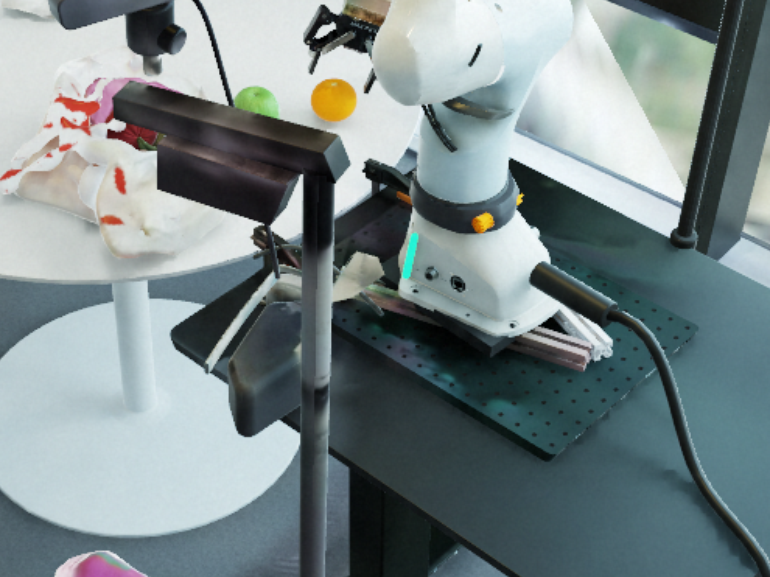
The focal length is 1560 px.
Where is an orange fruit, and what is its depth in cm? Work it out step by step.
Position in the image: (327, 103)
Opposite edges: (311, 99), (357, 99)
Span in the image = 357 - 311 = 46 px
Real span ≈ 7.2 cm
Distance = focal length * real span / span in the image = 1560 * 7.2 / 46 = 244.2 cm
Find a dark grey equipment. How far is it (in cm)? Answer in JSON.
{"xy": [262, 381], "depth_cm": 179.9}
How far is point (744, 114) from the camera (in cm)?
308.8
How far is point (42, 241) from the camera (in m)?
2.23
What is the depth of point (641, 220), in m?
3.50
